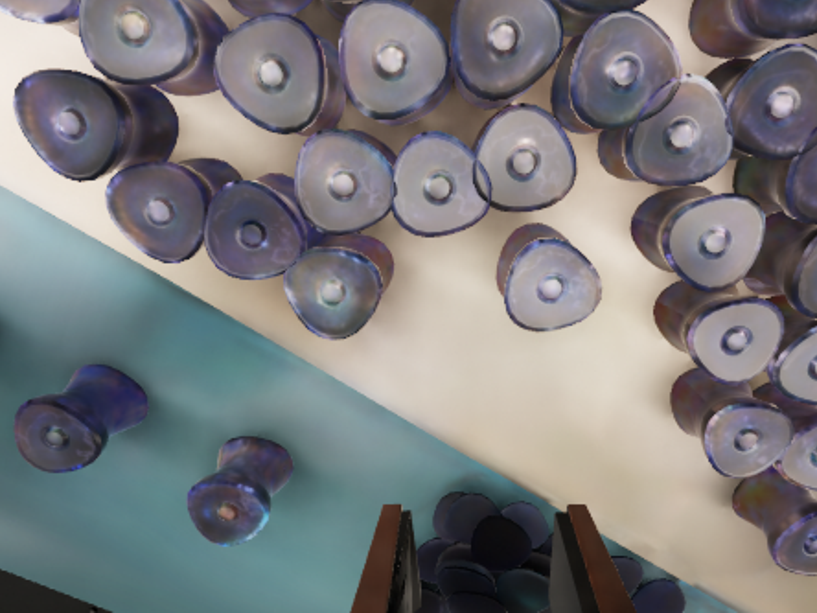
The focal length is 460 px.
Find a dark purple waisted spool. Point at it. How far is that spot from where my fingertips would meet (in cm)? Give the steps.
Where the fingertips would meet: at (483, 553), depth ≈ 10.7 cm
Dark purple waisted spool: at (91, 411), depth ≈ 12.5 cm
Ahead = object depth - fingertip depth = 12.5 - 10.7 = 1.8 cm
Right of the fingertips ≈ -10.5 cm
Down from the fingertips ≈ -2.8 cm
Straight-line distance = sqrt(ahead^2 + right^2 + down^2) = sqrt(1.8^2 + (-10.5)^2 + (-2.8)^2) = 11.0 cm
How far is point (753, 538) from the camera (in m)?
0.154
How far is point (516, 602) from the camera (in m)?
0.150
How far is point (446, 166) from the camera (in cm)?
10.0
